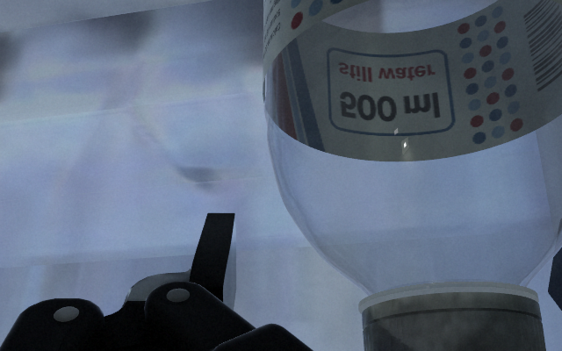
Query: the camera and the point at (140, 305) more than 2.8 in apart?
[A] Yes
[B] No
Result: A
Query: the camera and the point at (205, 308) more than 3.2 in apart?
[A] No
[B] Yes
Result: B
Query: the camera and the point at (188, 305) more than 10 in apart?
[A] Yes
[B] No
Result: B
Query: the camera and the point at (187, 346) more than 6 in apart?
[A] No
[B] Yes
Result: A
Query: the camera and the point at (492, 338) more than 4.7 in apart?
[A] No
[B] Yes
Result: A
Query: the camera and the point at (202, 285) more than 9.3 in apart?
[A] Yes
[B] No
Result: B
